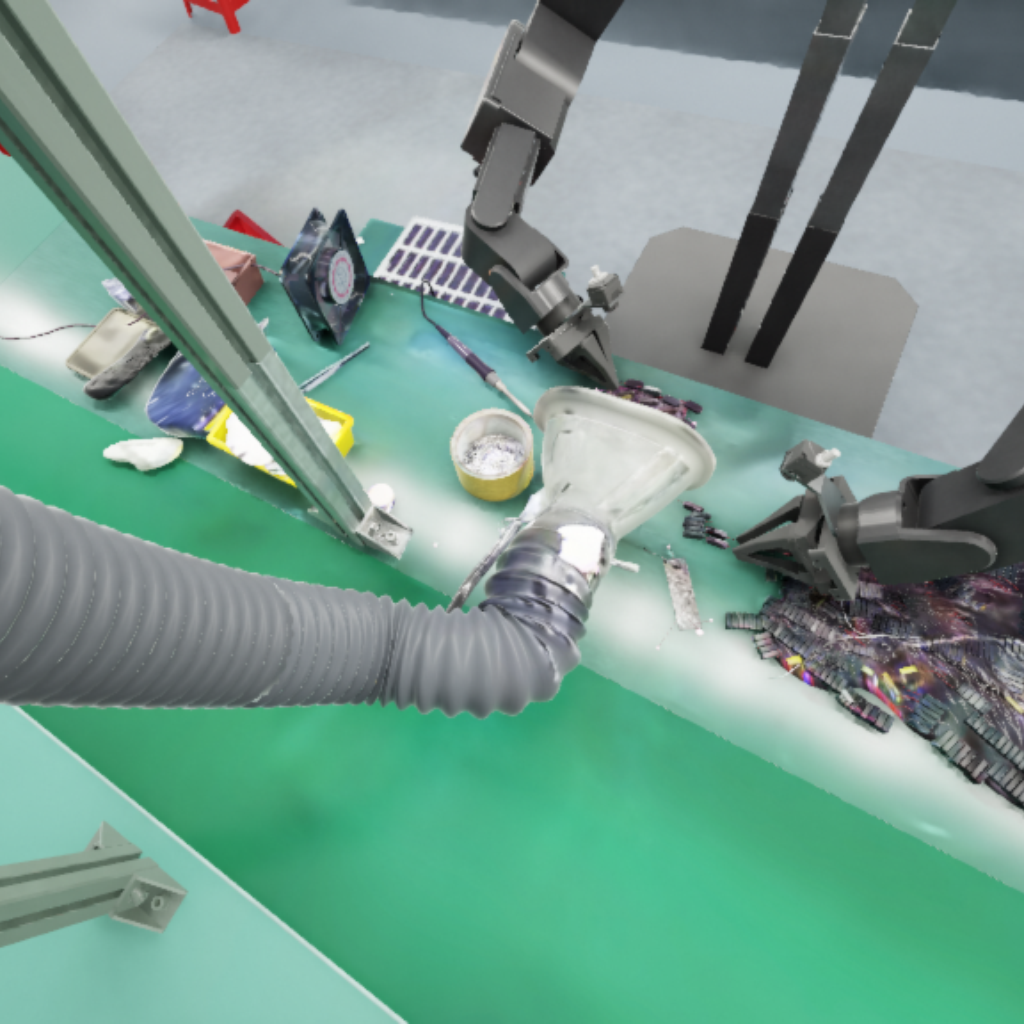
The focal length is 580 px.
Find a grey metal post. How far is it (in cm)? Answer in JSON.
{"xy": [267, 400], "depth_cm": 44.1}
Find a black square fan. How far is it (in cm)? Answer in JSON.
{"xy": [340, 272], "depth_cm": 76.5}
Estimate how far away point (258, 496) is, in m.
0.729
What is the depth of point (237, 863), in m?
0.564
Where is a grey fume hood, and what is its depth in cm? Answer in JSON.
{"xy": [434, 660], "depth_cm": 41.3}
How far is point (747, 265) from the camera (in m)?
1.076
